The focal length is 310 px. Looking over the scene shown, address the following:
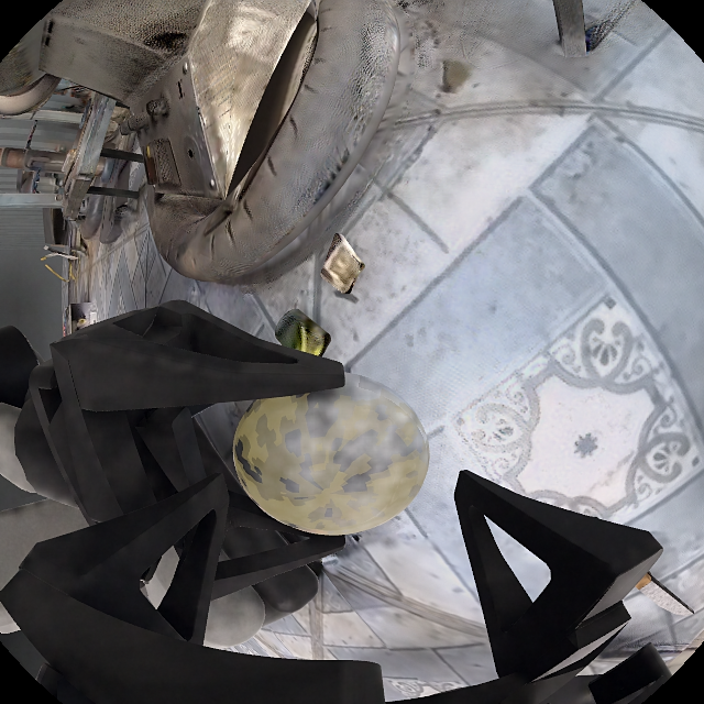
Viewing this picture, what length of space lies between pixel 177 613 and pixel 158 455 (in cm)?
7.7

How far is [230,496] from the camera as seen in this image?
0.14 metres

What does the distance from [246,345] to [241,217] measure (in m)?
0.18

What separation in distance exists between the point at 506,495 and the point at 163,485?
6.26 inches

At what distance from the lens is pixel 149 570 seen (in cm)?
9.4

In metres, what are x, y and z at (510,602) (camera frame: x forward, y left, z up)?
(0.069, -0.051, -0.080)

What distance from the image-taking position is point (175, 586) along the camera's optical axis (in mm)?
70

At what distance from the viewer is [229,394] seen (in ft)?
0.26

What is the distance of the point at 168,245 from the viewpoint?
0.32 metres

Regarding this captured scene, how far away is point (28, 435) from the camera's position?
77 millimetres

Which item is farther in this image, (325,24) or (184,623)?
(325,24)

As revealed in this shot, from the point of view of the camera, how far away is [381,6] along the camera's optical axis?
0.505ft

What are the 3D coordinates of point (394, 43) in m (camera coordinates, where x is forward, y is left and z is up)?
(0.172, -0.036, 0.260)

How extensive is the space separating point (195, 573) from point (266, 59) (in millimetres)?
338

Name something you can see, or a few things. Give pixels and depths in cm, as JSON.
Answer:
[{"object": "round cover", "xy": [315, 437], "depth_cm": 9.6}, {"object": "small beige block", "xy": [350, 266], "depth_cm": 25.7}, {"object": "dark grey tire", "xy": [336, 101], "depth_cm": 18.1}]

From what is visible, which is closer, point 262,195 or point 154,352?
point 154,352

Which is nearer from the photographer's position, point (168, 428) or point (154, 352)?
point (154, 352)

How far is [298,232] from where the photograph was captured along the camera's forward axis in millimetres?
266
